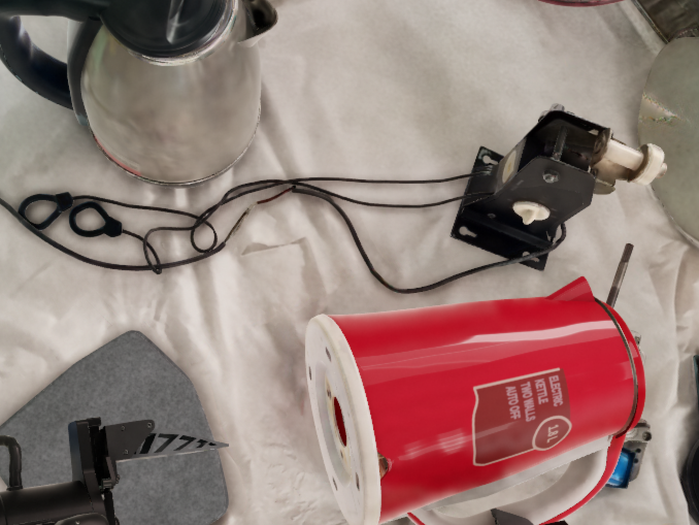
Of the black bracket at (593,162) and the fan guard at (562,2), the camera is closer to the black bracket.
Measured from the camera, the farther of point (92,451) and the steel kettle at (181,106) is the steel kettle at (181,106).
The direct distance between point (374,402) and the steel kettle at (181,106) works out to 11.1 inches.
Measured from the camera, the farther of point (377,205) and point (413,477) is point (377,205).
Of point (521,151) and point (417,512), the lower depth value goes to point (417,512).
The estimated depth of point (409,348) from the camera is 22.3 inches.
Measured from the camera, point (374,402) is 21.2 inches away.
